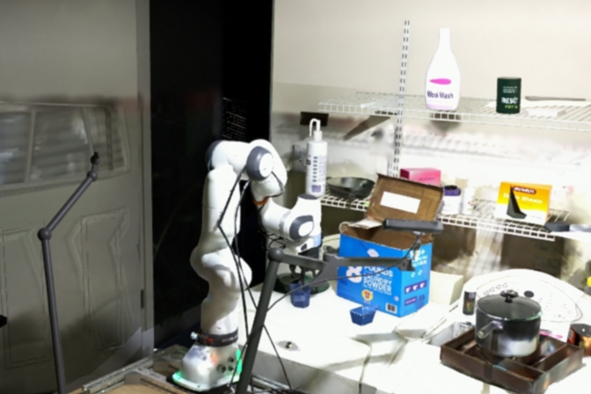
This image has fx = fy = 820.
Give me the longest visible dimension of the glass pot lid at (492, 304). Around 0.6ft.
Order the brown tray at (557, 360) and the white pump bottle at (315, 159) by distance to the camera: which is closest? The brown tray.
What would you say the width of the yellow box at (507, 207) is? Around 0.6ft.
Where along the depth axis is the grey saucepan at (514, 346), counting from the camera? Around 7.7ft.
